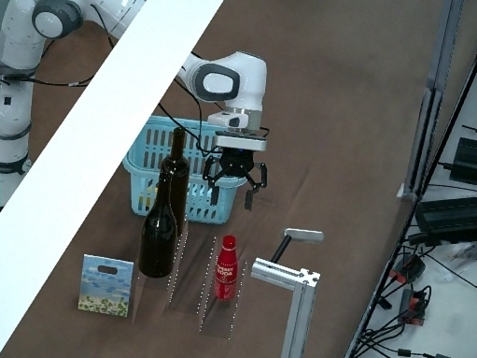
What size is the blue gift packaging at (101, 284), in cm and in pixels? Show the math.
Actual size ≈ 12.1 cm
Opposite edges: (81, 281), (130, 289)
Size in the image = √((130 - 81)² + (289 - 281)²) = 50 px
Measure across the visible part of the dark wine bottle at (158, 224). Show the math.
Actual size ≈ 8.1 cm
Opposite edges: (143, 223), (177, 226)
Size in the image = √((177 - 143)² + (226 - 223)²) = 34 px
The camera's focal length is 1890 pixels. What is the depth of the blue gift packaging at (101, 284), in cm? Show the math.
Depth = focal length × actual size / size in the image = 1890 × 12.1 / 50 = 457.4 cm
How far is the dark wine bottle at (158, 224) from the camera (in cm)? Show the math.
Depth = focal length × actual size / size in the image = 1890 × 8.1 / 34 = 450.3 cm
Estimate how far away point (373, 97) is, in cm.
536.9
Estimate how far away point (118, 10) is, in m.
4.38
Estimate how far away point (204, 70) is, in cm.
441.7
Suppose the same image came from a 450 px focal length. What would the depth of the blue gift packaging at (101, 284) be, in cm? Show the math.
Depth = focal length × actual size / size in the image = 450 × 12.1 / 50 = 108.9 cm
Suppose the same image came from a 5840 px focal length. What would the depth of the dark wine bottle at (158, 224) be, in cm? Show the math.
Depth = focal length × actual size / size in the image = 5840 × 8.1 / 34 = 1391.3 cm
